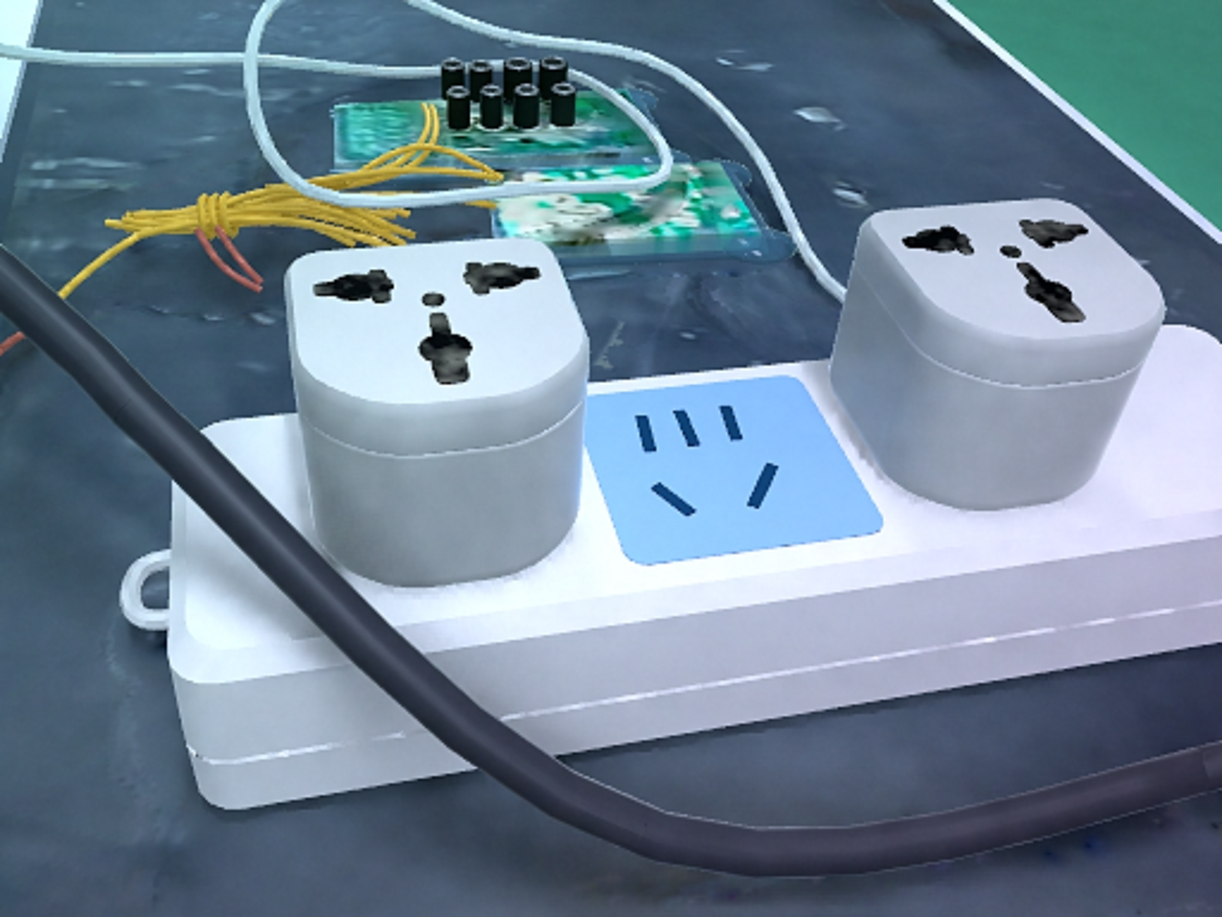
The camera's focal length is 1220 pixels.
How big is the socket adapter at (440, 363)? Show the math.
Actual span ≈ 4.5 cm
Edge pixels: (430, 243), (459, 582)
Apparent span = √((459 - 430)² + (582 - 243)²) = 340 px
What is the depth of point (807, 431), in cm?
18.6
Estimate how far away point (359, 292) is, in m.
0.15
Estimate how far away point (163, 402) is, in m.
0.14
